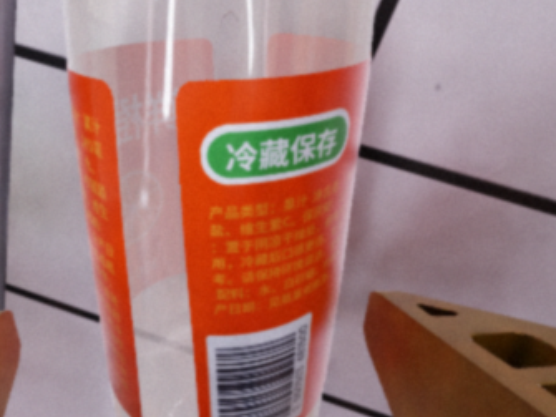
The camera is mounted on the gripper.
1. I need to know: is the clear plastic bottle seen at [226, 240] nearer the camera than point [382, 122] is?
Yes
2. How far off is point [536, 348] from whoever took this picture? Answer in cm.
7.8
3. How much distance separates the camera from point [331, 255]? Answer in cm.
7.9
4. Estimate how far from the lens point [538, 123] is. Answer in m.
0.116
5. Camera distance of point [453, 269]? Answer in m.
0.140
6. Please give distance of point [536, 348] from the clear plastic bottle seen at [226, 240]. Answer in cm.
5.3
